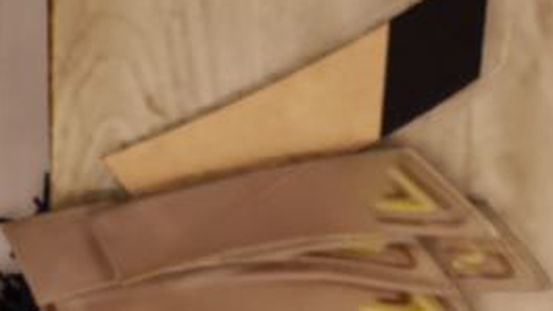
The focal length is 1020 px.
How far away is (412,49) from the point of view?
15.36 inches

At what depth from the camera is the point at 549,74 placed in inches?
15.31

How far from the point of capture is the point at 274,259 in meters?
0.388

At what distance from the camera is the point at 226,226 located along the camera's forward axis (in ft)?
1.273

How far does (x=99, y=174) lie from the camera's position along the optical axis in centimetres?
40.4

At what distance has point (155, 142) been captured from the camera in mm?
398

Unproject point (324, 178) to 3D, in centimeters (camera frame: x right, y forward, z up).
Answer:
(1.8, 38.8, -0.9)

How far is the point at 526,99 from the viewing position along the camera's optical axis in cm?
39.0

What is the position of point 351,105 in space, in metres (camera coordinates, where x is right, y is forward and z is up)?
(0.029, 0.393, 0.019)

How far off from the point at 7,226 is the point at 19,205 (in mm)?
557

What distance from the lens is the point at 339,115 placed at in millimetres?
393

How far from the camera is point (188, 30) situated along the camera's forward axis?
0.401 meters

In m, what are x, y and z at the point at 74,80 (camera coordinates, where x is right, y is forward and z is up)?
(-0.076, 0.405, 0.029)
